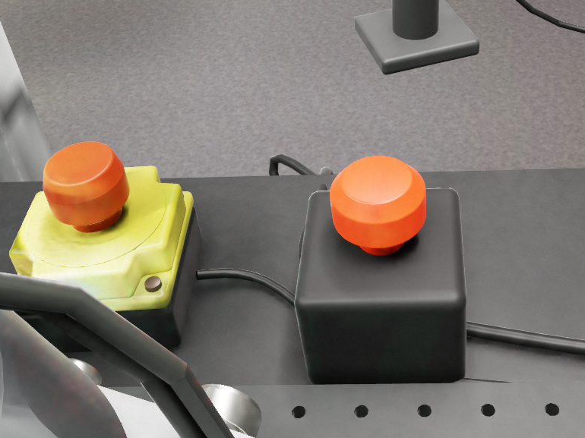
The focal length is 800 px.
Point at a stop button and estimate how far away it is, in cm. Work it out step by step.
Location: (381, 319)
Edges: (298, 270), (464, 268)
Span in the image = sqrt((464 - 298)^2 + (270 - 268)^2) = 166 px
True span ≈ 6.7 cm
Depth = focal length * true span / span in the image = 800 * 6.7 / 166 = 32.3 cm
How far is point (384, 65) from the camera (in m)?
0.520
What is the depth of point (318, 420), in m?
0.319
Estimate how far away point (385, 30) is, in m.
0.546
